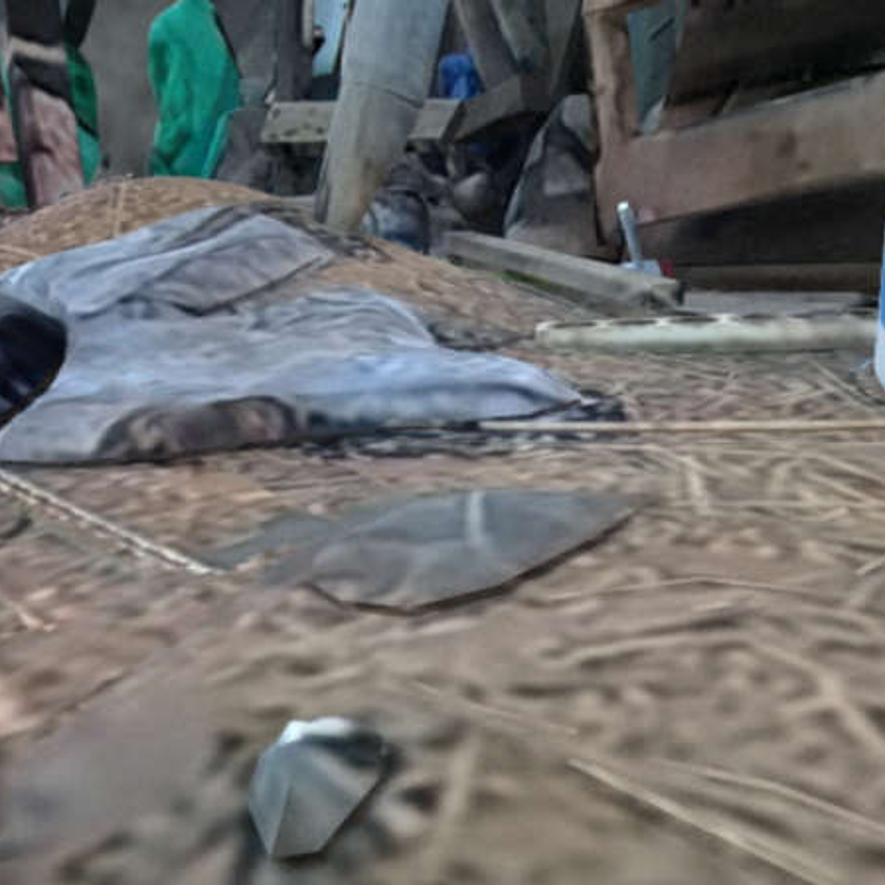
To pick up the small grey shard, how wide is it across? No need to be exact.
about 2 cm
Depth of the green cloth from the viewer? No need to be exact.
about 121 cm
